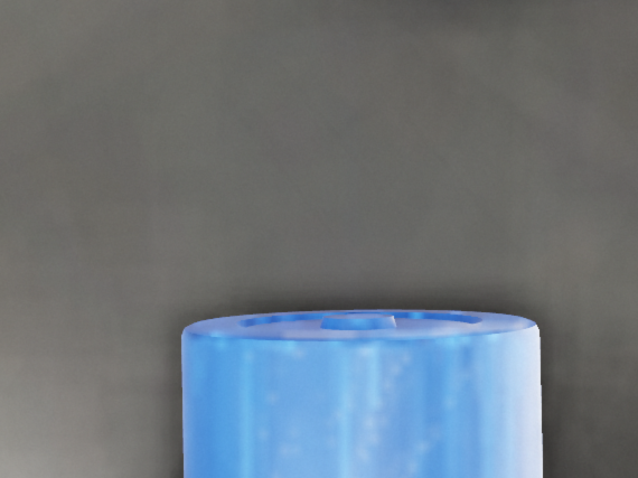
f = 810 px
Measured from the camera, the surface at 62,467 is 0.09 m away.
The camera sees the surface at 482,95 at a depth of 0.09 m.
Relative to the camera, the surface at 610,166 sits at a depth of 0.09 m.
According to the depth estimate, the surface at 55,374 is 0.09 m from the camera.
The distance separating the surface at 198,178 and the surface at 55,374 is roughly 0.03 m.
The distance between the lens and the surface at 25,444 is 0.09 m.
